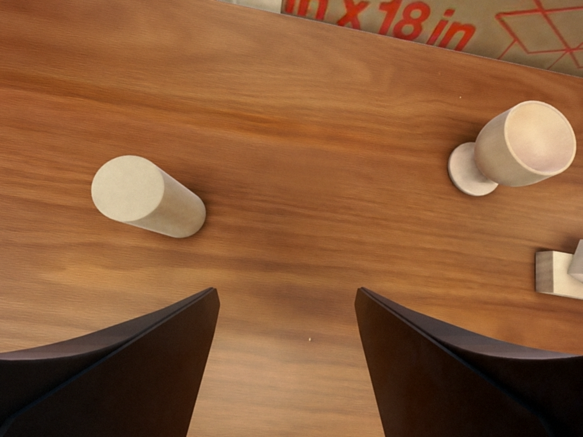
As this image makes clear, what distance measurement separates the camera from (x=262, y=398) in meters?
0.19

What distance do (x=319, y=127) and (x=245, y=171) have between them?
0.06 meters

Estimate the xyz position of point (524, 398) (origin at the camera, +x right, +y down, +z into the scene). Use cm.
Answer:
(3.1, 2.4, 4.1)

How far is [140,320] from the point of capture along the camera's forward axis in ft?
0.25

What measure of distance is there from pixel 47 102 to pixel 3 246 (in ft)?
0.31

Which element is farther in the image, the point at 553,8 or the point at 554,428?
the point at 553,8

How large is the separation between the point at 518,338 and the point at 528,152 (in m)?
0.13

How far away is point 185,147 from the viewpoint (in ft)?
0.69

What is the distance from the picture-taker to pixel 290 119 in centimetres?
22.4

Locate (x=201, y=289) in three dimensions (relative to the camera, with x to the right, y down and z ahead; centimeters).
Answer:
(-5.7, 4.5, 19.6)

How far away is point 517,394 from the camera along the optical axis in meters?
0.04

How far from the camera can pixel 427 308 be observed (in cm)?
21.3

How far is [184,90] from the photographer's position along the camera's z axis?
8.59 inches

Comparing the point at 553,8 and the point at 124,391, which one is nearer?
the point at 124,391

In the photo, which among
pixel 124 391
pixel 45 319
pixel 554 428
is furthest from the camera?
pixel 45 319

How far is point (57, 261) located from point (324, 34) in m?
0.24

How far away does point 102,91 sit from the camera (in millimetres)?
211

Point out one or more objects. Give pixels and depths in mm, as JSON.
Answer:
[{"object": "rectangular wooden block", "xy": [549, 281], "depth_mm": 215}, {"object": "wooden goblet cup", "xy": [522, 151], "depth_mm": 205}, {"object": "wooden cylinder block", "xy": [139, 185], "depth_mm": 143}]
